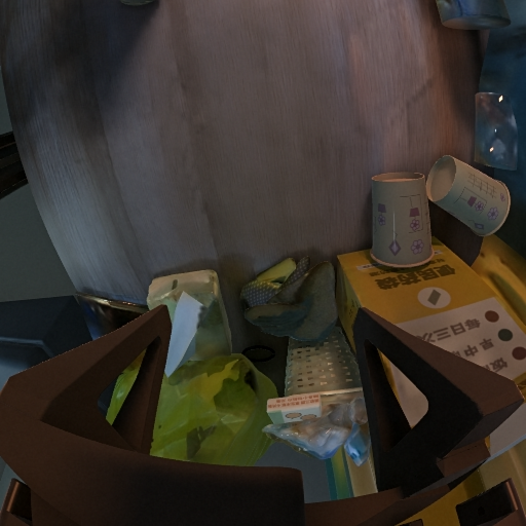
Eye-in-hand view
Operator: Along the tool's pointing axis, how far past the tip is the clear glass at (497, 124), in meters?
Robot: 0.133 m
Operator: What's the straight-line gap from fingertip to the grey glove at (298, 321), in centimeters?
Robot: 19.8 cm
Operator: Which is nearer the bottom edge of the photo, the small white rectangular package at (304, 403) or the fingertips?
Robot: The small white rectangular package at (304, 403)
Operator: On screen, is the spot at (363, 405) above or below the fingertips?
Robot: Below
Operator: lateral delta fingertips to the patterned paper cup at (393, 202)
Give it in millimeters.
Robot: 120 mm right
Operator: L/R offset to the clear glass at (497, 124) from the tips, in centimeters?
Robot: 24.2 cm right
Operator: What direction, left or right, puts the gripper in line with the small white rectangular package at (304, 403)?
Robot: Right
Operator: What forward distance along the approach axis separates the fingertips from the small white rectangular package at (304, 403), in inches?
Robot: 2.5 in
